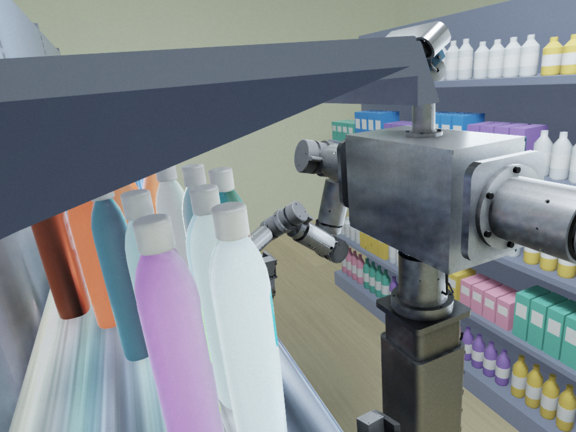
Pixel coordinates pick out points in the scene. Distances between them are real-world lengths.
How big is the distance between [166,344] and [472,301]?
2.131 meters

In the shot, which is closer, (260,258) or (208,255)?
(260,258)

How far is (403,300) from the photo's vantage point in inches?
35.74

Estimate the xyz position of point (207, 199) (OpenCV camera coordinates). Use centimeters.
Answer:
(-6.8, -1.4, 36.1)

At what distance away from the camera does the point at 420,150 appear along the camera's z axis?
72.0cm

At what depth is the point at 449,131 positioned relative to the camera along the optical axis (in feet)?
2.761

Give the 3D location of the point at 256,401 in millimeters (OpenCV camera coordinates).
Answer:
(-24, 144, 325)

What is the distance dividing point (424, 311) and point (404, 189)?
26.9 cm

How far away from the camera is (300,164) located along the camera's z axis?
3.905 feet

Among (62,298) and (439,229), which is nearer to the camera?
(62,298)

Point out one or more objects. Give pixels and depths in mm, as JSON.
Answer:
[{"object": "white bottle", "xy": [260, 386], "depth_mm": 322}, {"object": "purple bottle", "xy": [178, 327], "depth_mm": 285}]

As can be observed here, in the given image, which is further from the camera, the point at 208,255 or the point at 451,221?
the point at 451,221

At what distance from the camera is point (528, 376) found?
6.186 feet

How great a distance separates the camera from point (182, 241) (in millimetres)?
529

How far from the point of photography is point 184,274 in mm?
288

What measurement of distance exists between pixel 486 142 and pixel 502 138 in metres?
0.046

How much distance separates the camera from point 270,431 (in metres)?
0.338

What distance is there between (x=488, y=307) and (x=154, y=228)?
2.090 m
